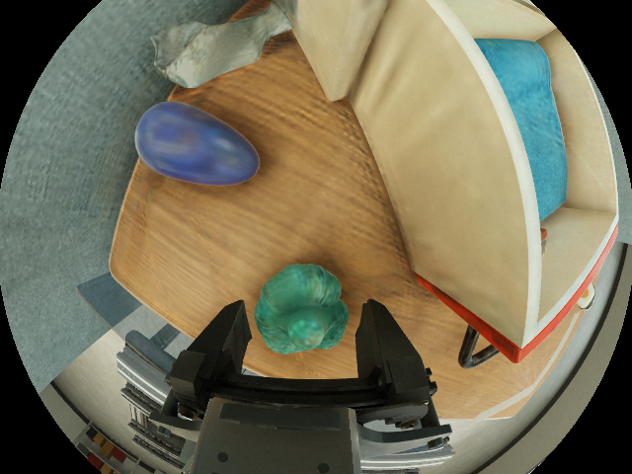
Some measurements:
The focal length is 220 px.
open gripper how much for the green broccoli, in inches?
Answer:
1.8 inches.
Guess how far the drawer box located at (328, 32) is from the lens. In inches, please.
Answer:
2.2 inches.
